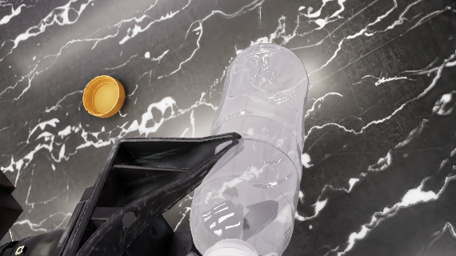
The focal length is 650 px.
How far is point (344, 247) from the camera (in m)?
0.53
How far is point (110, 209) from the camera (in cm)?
35.4
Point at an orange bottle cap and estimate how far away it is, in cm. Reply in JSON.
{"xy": [107, 102], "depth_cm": 63.8}
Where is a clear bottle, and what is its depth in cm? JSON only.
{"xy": [261, 78], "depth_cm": 44.6}
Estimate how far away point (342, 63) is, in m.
0.58
